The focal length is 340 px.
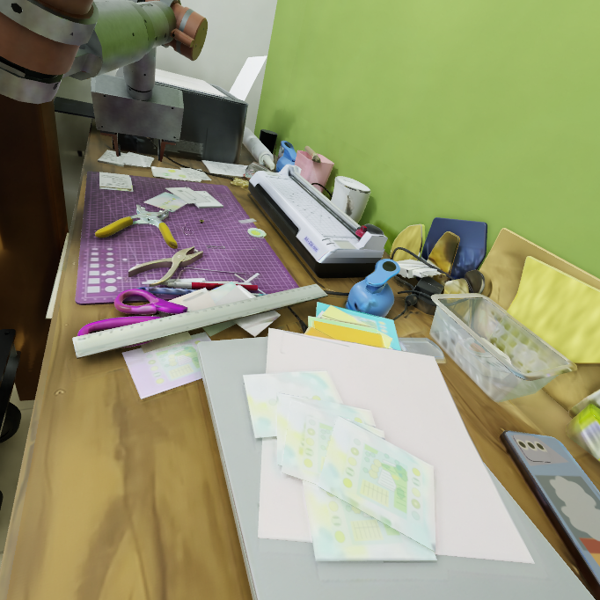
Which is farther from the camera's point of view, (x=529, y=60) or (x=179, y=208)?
(x=179, y=208)

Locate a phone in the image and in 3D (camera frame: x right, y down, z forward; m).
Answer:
(597, 543), at (0.262, 0.213, 0.314)

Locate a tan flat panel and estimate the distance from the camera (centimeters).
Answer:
[511,265], 52.2 centimeters

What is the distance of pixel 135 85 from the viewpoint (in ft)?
1.743

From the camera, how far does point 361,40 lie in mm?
802

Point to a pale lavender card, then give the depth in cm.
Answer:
[169, 362], 35.6 cm

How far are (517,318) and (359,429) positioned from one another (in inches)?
13.62

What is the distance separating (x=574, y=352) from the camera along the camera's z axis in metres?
0.455

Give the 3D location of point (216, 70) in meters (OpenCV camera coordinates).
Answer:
(-0.315, -0.867, 1.248)

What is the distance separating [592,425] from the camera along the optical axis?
1.343ft

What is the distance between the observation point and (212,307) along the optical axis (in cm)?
41.5

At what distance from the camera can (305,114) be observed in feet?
3.438

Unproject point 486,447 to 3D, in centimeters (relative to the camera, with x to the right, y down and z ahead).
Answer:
(20.4, 16.0, 38.3)

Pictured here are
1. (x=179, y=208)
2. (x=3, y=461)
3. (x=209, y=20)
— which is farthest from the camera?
(x=209, y=20)

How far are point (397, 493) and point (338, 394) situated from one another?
0.099 meters

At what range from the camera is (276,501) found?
0.838 ft

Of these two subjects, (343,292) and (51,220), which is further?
(51,220)

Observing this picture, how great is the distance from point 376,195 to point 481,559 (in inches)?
26.67

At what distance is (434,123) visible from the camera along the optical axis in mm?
633

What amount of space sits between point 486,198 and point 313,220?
287 mm
